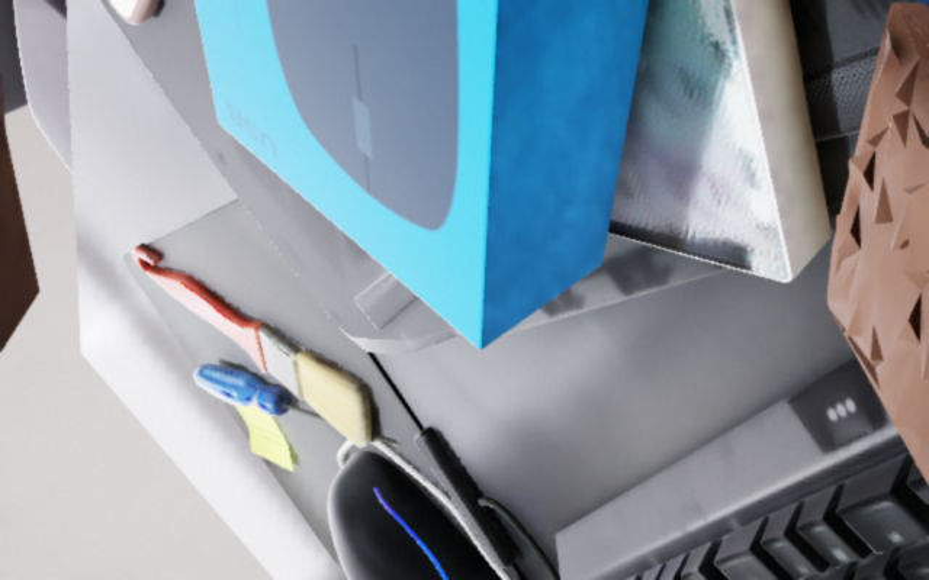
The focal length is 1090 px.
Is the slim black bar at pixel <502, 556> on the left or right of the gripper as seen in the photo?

Confirmed: right.

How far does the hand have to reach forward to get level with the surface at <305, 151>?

It's 15.0 centimeters.

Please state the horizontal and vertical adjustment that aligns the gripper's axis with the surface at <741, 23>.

It's 5.3 centimeters right and 2.5 centimeters down.

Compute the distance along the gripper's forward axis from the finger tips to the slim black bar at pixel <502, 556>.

The slim black bar at pixel <502, 556>: 29.6 centimeters.

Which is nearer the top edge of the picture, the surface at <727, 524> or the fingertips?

The fingertips are closer to the top edge than the surface at <727, 524>.

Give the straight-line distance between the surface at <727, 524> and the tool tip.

28.9 centimeters, roughly.

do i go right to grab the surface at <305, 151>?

no

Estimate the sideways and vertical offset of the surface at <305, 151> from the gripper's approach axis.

Move the gripper 3.3 centimeters left and 6.5 centimeters down.

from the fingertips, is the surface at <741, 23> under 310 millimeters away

yes

